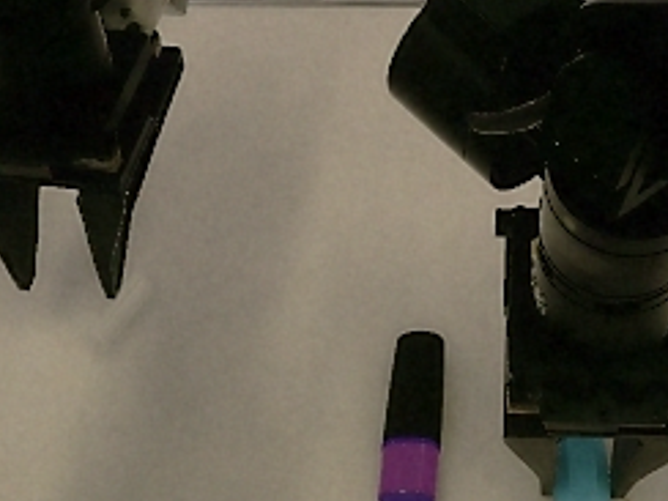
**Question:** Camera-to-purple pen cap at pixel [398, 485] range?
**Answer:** 64.0 centimetres.

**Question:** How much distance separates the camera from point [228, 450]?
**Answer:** 68.5 centimetres.

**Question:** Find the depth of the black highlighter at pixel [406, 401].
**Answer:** 67.8 centimetres.

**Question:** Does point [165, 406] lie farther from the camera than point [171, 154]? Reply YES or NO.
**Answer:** NO.

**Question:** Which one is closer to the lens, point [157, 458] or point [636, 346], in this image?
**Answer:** Point [636, 346].

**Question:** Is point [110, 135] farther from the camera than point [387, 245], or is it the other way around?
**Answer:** Point [387, 245].

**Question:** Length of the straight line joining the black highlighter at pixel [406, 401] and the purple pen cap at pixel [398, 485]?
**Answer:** 5.1 centimetres.

